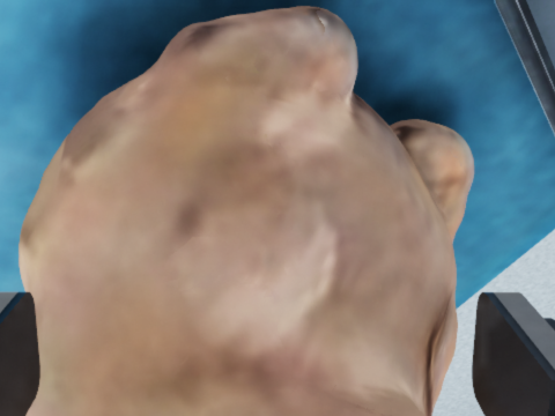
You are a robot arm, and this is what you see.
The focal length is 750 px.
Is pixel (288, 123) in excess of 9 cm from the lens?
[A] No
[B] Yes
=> B
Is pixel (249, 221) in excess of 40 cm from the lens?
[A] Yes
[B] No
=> B
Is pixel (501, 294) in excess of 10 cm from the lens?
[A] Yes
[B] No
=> A
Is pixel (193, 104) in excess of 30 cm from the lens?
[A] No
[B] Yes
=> A
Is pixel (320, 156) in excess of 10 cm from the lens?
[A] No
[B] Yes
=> B
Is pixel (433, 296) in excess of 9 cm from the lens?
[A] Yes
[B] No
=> A
